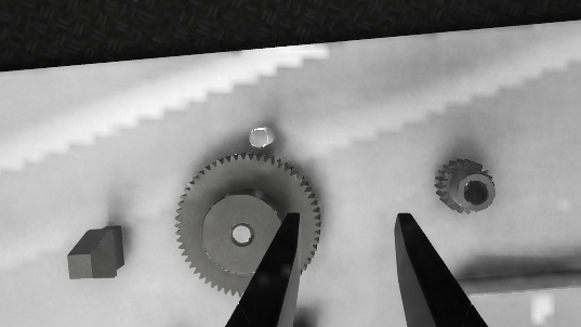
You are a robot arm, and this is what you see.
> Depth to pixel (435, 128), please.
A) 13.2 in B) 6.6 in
B
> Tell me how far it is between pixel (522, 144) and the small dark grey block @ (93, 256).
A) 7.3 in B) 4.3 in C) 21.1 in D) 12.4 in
A
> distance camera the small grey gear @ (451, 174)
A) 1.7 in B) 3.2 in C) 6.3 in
C
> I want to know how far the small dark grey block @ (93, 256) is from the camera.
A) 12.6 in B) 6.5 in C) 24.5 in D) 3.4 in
B
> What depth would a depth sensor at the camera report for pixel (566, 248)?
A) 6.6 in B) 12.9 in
A
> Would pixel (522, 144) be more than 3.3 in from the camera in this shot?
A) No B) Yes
B
